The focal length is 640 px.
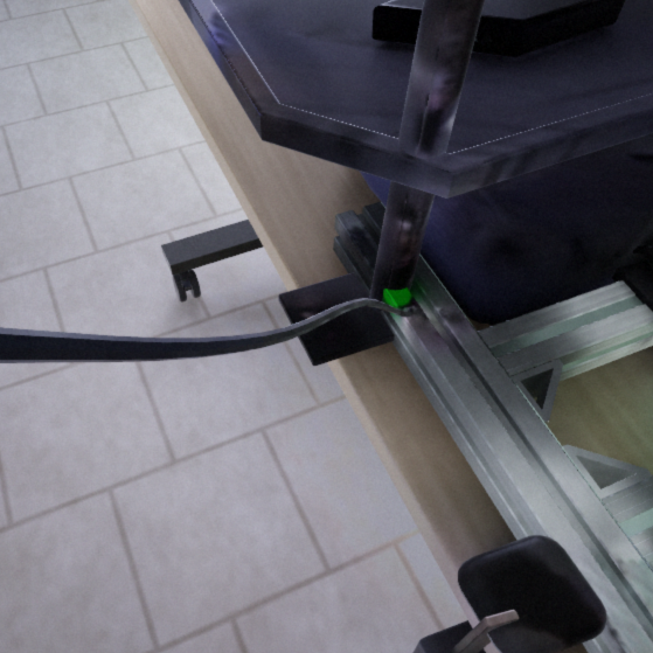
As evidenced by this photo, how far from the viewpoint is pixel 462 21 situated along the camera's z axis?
1.032 feet

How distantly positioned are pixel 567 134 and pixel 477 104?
5.9 cm

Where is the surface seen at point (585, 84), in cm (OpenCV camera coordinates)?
(17.0, -15.8, 43.8)

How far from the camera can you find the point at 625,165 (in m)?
0.50

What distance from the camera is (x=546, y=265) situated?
0.44 m

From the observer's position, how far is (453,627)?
394 millimetres

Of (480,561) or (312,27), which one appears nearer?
(480,561)

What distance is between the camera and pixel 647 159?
50.3 centimetres

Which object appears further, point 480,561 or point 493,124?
point 493,124

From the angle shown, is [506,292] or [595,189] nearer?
[506,292]

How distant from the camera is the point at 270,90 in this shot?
0.41m

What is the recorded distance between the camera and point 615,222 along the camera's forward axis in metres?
0.46

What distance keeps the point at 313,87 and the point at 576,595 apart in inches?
13.18

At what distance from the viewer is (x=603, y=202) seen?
0.47 meters

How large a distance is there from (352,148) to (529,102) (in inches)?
4.93

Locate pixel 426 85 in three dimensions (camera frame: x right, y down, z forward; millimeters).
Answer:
(52, -125, 342)

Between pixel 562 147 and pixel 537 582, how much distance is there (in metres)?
0.25
